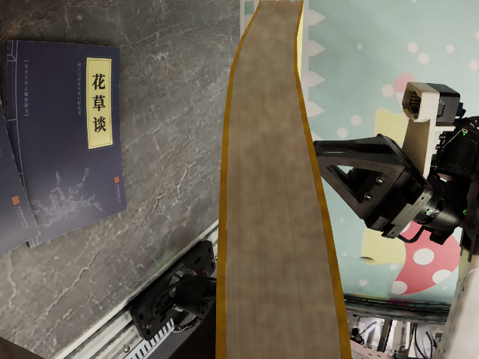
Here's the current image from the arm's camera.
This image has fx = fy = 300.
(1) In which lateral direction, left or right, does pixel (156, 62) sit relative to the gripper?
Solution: left
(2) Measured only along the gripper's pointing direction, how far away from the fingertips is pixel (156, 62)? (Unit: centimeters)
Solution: 29.6
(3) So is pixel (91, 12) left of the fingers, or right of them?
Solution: left
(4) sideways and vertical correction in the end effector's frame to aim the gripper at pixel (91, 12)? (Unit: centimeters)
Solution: left by 19.6, then up by 9.6
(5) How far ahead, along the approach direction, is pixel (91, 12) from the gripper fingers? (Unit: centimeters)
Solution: 21.4
